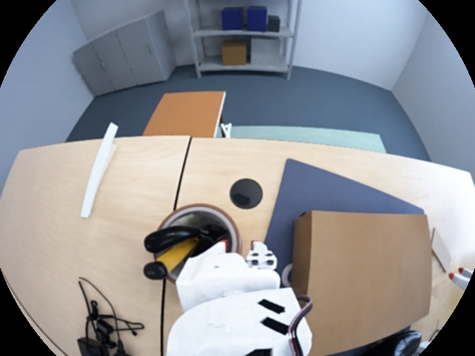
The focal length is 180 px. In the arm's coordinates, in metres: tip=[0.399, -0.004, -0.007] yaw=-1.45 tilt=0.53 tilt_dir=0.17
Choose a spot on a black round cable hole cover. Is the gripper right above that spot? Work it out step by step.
Black round cable hole cover: at (240, 192)
Going straight down, the gripper lands at: (239, 244)
Error right in the picture ≈ 0.002 m
Error up in the picture ≈ 0.089 m
Picture right, in the arm's axes = (cos(yaw), sin(yaw)) = (cos(-1.45), sin(-1.45)) = (0.121, -0.993)
Picture up, in the arm's axes = (-sin(yaw), cos(yaw)) = (0.993, 0.121)
Move = error right · picture right + error up · picture up = 0.002 · (0.121, -0.993) + 0.089 · (0.993, 0.121) = (0.089, 0.009) m
New position = tip + move = (0.399, -0.004) + (0.089, 0.009) = (0.488, 0.005) m
Length of the move = √(0.089² + 0.009²) = 0.089 m
Lined up (within 0.02 m)? 0.089 ≥ 0.02, so no
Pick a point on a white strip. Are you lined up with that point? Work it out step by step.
White strip: at (102, 165)
Going straight down, the gripper lands at: (239, 244)
Error right in the picture ≈ -0.317 m
Error up in the picture ≈ 0.152 m
Picture right, in the arm's axes = (cos(yaw), sin(yaw)) = (cos(-1.45), sin(-1.45)) = (0.121, -0.993)
Picture up, in the arm's axes = (-sin(yaw), cos(yaw)) = (0.993, 0.121)
Move = error right · picture right + error up · picture up = -0.317 · (0.121, -0.993) + 0.152 · (0.993, 0.121) = (0.113, 0.333) m
New position = tip + move = (0.399, -0.004) + (0.113, 0.333) = (0.512, 0.329) m
Length of the move = √(0.113² + 0.333²) = 0.352 m
Lined up (within 0.02 m)? 0.352 ≥ 0.02, so no
